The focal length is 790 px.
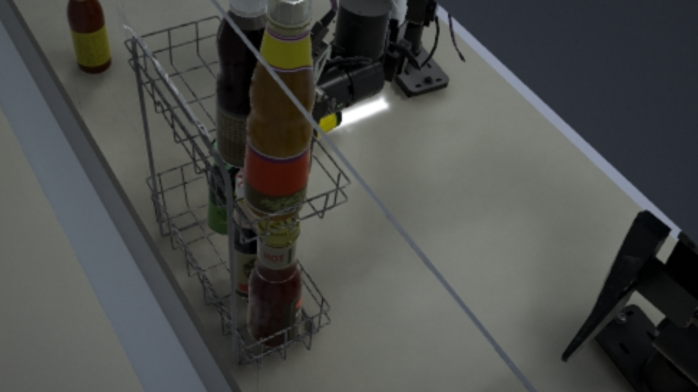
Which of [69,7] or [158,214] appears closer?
[158,214]

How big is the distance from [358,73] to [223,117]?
0.768 ft

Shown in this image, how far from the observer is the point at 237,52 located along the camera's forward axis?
0.637m

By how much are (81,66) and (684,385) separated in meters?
0.892

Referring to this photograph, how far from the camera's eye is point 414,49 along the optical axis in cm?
121.6

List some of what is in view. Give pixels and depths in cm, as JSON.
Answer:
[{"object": "grey wire rack", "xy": [226, 177], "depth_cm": 63.3}, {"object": "chili sauce bottle", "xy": [85, 30], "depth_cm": 109.6}]

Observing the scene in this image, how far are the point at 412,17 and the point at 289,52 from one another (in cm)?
59.6

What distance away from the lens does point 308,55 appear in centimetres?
58.5

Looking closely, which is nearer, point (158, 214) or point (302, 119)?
point (302, 119)

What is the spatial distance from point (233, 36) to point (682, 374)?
585 mm

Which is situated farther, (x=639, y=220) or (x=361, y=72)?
(x=361, y=72)

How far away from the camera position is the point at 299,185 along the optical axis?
2.224 ft

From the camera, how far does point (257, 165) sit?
655 millimetres

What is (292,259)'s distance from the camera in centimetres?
78.0

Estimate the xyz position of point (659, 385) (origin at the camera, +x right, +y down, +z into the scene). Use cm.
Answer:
(33.7, 20.6, 87.6)

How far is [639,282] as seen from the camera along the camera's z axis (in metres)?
0.576

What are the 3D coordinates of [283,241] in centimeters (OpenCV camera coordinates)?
(-6.2, 4.3, 74.4)

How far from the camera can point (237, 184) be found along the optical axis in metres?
0.785
